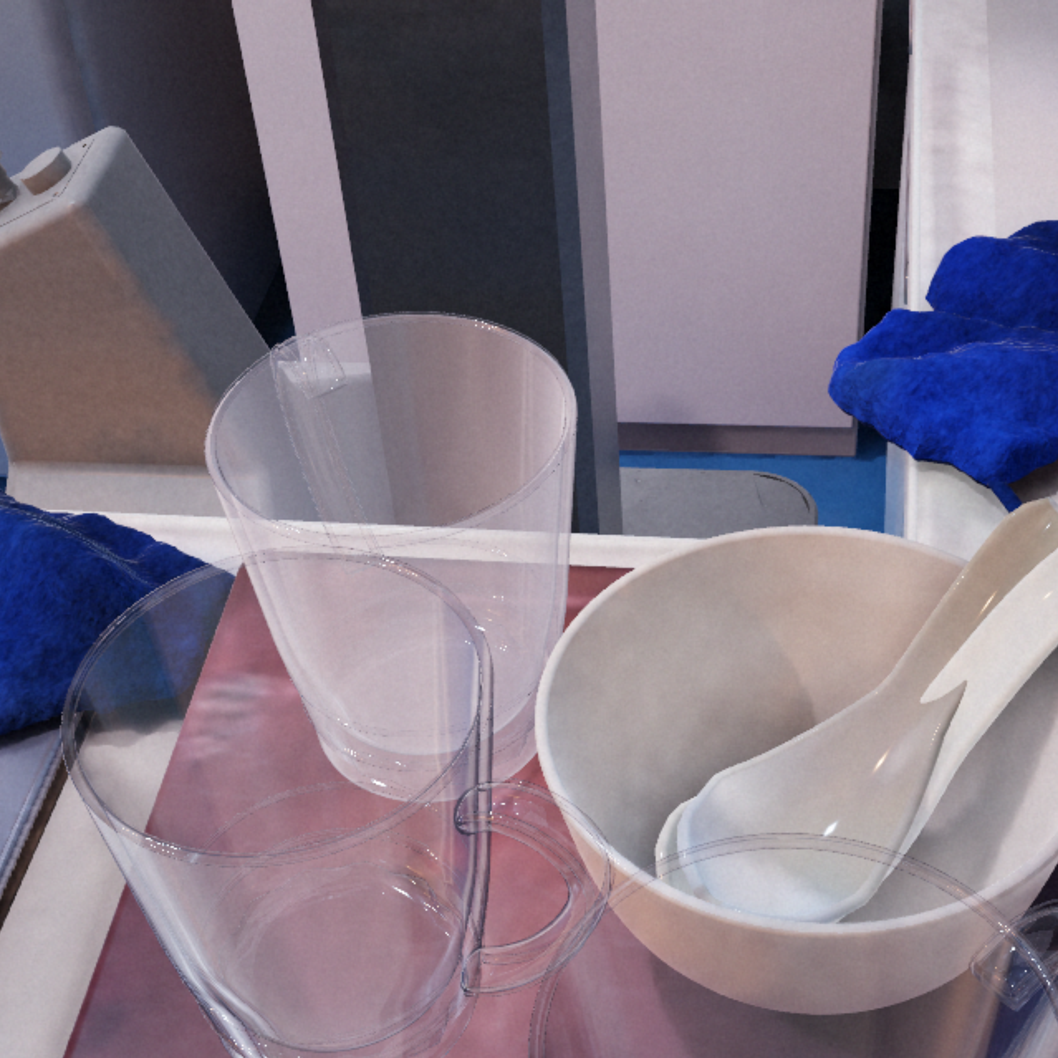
**How wide do my fingers need to spread to hold the clear mug located at (308, 757), in cm? Digits only.**
7.8

**Length of the clear mug located at (308, 757), in cm? Digits only.**
11.3

**Between the soup spoons located at (964, 641) and the clear mug located at (308, 757), what's the distance, in cm? Digits only.**
14.4

